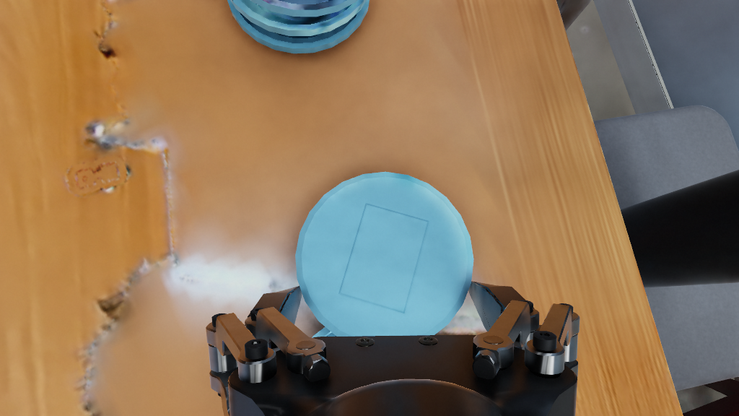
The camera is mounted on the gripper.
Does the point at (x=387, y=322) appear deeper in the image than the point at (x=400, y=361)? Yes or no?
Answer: Yes
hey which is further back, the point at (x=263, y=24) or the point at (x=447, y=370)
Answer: The point at (x=263, y=24)
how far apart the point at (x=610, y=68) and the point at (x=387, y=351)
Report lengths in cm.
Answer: About 123.1 centimetres
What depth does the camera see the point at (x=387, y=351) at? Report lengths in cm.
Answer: About 13.3 centimetres
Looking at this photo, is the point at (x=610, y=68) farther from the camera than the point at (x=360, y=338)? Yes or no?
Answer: Yes
